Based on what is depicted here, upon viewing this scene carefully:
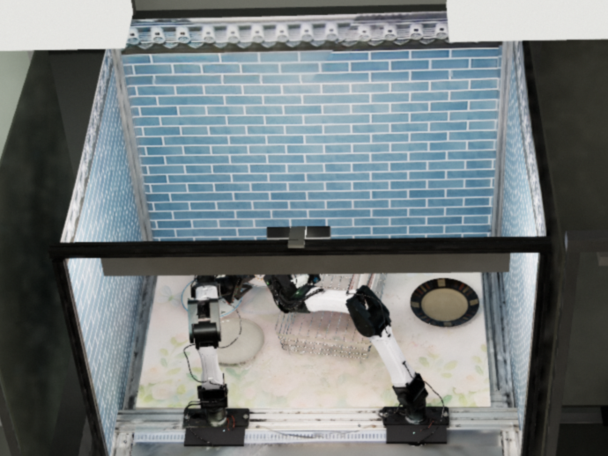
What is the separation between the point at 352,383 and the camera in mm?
4327

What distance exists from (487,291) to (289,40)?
1105 mm

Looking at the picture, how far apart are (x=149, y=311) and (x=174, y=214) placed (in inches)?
13.58

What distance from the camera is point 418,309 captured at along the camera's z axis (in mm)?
4529

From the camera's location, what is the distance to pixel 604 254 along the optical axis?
3359mm

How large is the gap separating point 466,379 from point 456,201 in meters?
0.66

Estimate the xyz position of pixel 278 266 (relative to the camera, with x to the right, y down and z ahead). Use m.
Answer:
(-0.065, 0.096, 3.444)

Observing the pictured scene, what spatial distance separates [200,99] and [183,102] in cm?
5.7

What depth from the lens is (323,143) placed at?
177.10 inches

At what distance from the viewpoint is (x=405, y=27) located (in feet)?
13.74

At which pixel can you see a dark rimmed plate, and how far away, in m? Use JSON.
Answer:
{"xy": [437, 296], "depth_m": 4.587}

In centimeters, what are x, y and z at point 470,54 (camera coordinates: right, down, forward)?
(51.4, -53.9, 425.2)

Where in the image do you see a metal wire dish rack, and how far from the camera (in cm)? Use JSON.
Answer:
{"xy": [281, 334], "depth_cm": 434.7}

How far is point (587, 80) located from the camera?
430.7 cm

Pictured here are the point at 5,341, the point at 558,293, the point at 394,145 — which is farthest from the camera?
the point at 394,145

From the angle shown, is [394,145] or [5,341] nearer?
[5,341]

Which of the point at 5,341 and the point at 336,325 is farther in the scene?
the point at 336,325

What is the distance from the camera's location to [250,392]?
170.11 inches

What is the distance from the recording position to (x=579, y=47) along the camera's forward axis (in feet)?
13.87
